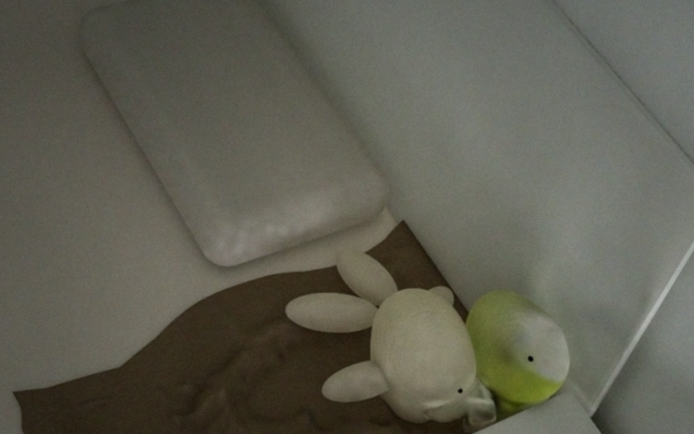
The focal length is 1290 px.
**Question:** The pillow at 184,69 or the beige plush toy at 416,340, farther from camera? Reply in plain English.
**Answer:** Probably the pillow.

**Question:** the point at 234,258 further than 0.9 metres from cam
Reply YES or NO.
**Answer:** YES

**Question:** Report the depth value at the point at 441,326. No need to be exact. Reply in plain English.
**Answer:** I'd say 2.0 metres.

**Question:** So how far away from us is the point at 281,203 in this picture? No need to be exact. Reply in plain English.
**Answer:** I'd say 2.3 metres.

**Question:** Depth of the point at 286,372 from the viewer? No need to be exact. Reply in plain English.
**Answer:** That's 2.2 metres.

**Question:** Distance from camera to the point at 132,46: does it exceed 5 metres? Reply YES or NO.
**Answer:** NO

